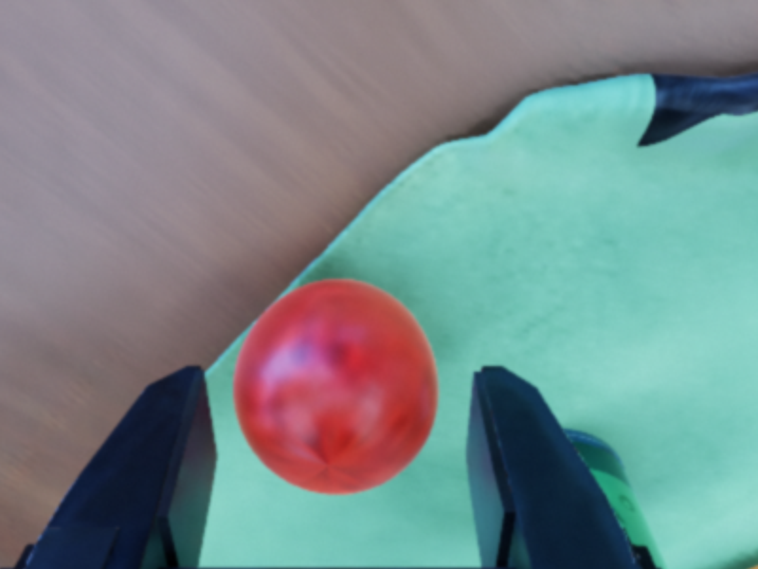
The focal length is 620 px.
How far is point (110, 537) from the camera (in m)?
0.086
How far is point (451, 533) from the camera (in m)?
0.193
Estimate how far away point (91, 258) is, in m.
0.150
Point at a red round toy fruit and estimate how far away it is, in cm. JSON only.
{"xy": [311, 368], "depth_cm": 11.4}
